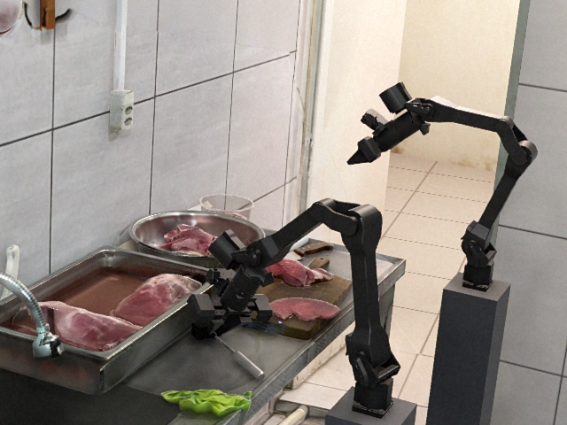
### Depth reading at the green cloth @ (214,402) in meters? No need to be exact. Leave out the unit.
2.2

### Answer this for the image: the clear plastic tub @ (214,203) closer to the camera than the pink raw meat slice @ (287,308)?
no

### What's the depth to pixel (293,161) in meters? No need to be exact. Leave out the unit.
3.8

